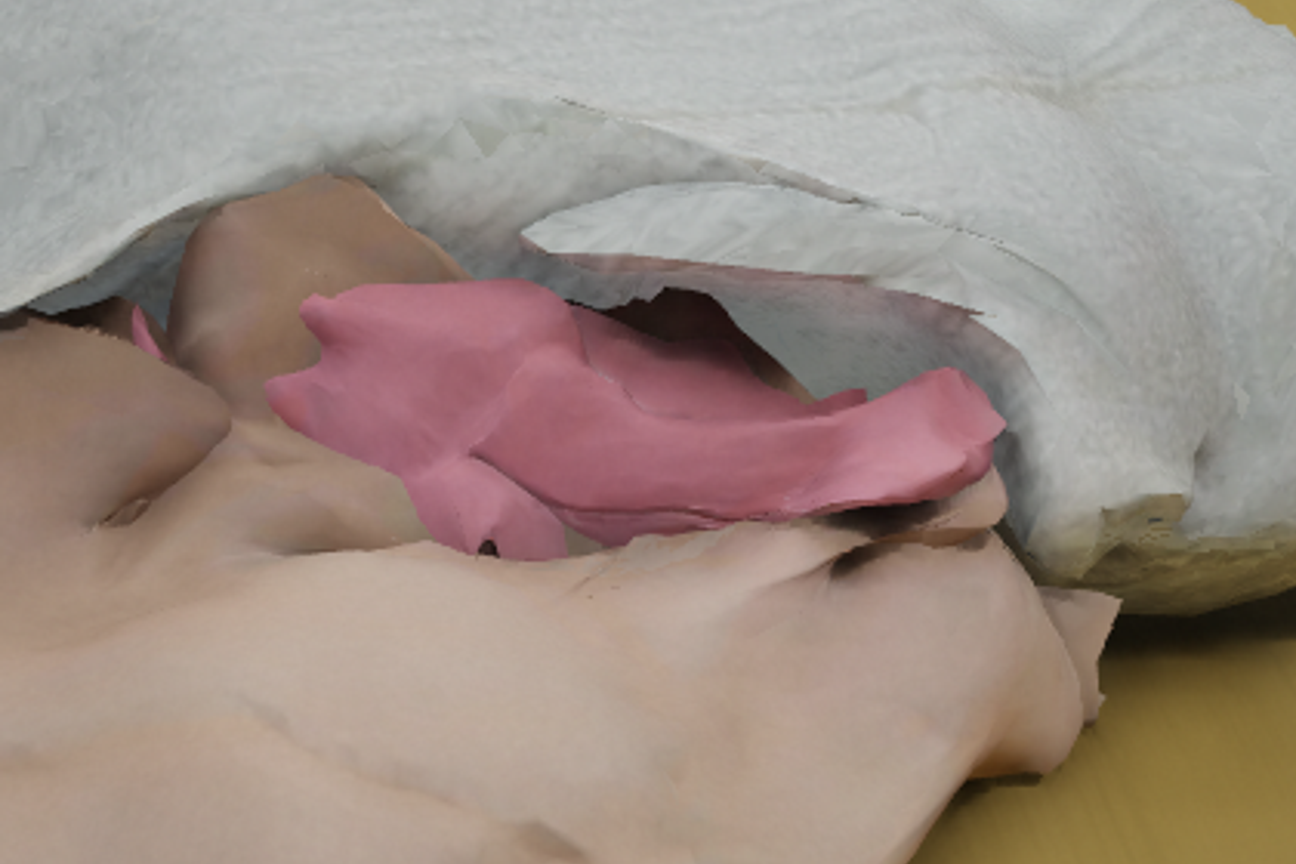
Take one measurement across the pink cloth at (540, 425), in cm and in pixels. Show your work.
Actual size ≈ 8.9 cm
Edge pixels: (287, 373), (911, 502)
Apparent size = √((911 - 287)² + (502 - 373)²) = 637 px
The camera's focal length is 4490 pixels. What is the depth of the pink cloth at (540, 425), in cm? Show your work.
Depth = focal length · actual size / apparent size = 4490 · 8.9 / 637 = 62.7 cm
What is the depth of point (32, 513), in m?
0.62
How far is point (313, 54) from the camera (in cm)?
63.5
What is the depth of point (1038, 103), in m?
0.66
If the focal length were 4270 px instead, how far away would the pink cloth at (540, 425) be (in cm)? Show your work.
Depth = focal length · actual size / apparent size = 4270 · 8.9 / 637 = 59.7 cm
